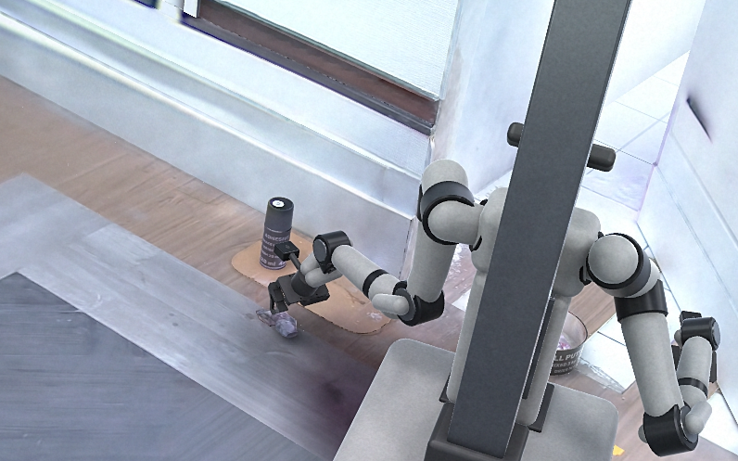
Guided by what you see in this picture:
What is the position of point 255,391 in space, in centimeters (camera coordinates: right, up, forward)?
(-23.3, -33.1, 269.5)

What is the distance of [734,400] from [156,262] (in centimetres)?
133.6

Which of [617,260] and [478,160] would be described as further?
[478,160]

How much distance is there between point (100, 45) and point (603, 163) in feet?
5.72

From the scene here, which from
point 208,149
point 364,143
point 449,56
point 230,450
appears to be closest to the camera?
point 230,450

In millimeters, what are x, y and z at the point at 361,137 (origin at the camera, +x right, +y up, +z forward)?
(-18, 214, 3018)

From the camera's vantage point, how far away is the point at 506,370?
2.13 m

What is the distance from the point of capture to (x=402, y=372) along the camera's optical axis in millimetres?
2518

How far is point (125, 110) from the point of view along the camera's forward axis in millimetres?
3432

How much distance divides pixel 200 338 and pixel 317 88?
650 millimetres

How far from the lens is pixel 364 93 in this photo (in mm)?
2969

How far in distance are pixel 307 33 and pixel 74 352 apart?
892 mm

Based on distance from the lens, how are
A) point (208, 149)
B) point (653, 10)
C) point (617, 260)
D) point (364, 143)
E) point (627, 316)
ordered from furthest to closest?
1. point (653, 10)
2. point (208, 149)
3. point (364, 143)
4. point (627, 316)
5. point (617, 260)

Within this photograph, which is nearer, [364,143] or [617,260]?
[617,260]

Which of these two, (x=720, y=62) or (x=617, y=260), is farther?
(x=720, y=62)

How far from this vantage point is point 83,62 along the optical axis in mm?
3457

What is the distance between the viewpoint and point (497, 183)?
3.60 meters

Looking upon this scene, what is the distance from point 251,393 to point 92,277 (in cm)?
50.8

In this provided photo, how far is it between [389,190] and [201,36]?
61.5cm

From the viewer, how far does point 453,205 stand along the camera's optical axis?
2198 mm

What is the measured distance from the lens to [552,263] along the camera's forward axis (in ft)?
6.60

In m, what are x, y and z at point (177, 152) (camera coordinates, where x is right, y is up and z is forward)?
(-0.493, 0.201, 3.376)

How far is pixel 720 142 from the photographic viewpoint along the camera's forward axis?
304.9 cm
